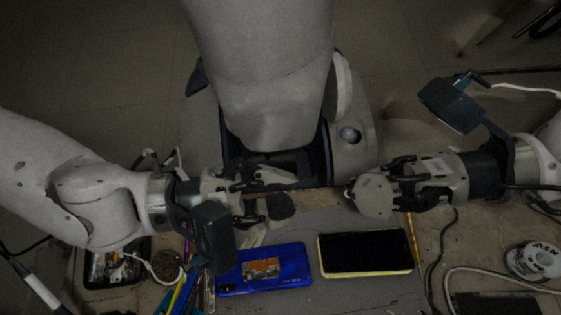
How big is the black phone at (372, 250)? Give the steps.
True size ~ 14.2 cm
Edge pixels: (320, 254), (410, 248)
Size in the image = sqrt((410 - 320)**2 + (254 - 248)**2) = 90 px
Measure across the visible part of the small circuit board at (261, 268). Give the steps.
True size ~ 6.6 cm
Edge pixels: (242, 272), (280, 266)
Size in the image = sqrt((280 - 242)**2 + (272 - 266)**2) = 38 px
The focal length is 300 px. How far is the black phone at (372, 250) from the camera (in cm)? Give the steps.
Depth = focal length * true size / size in the image = 300 * 14.2 / 90 = 47.3 cm
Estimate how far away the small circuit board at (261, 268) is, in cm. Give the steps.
Depth = focal length * true size / size in the image = 300 * 6.6 / 38 = 52.1 cm
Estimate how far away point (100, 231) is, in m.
0.36
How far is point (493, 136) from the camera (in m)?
0.32
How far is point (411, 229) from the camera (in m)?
0.51
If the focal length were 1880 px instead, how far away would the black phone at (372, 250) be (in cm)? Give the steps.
Depth = focal length * true size / size in the image = 1880 * 14.2 / 90 = 296.6 cm
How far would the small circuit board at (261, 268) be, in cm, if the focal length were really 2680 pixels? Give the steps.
Depth = focal length * true size / size in the image = 2680 * 6.6 / 38 = 465.5 cm
